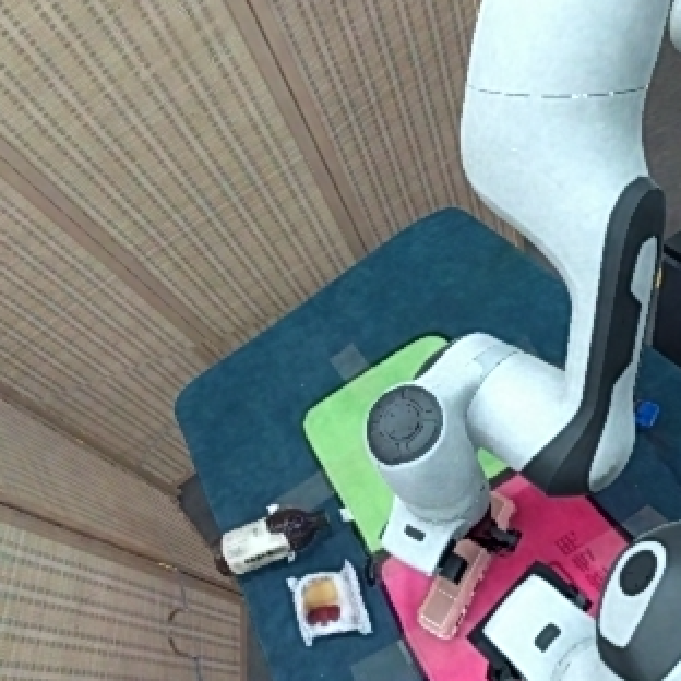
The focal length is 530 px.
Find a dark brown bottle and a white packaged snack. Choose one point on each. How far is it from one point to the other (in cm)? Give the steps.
Dark brown bottle: at (236, 548), depth ≈ 81.2 cm
White packaged snack: at (332, 607), depth ≈ 73.8 cm
Gap across the image ≈ 15.2 cm
Depth gap = 81.2 - 73.8 = 7.4 cm
Straight-line distance = √(gap across the image² + depth gap²) = √(15.2² + 7.4²) = 16.9 cm
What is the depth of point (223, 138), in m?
1.148
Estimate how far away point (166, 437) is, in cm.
179.7
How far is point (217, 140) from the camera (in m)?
1.147
